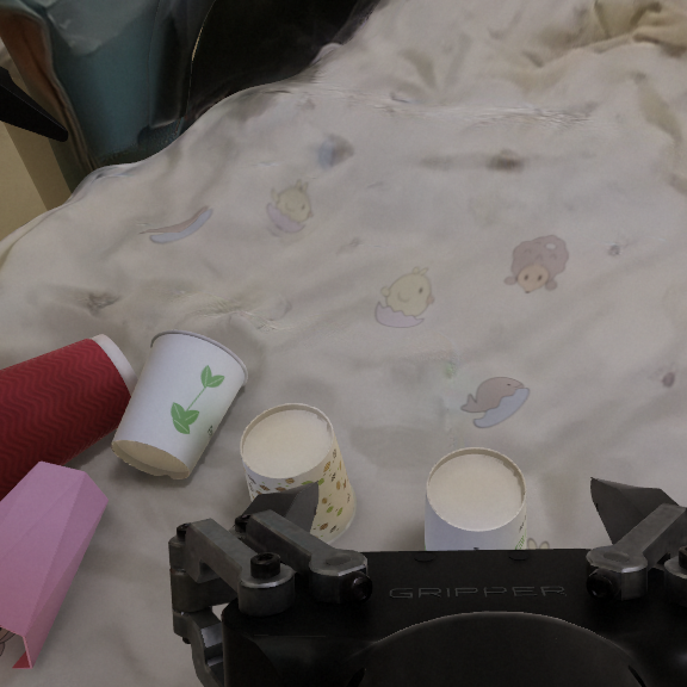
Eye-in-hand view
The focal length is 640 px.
> width of the white paper cup at (192, 383)?
5.9 cm
> how long is the white paper cup at (192, 383)
10.2 cm
> How far does the camera sit from the pink faceted plastic cup at (44, 521)?
35.4 cm
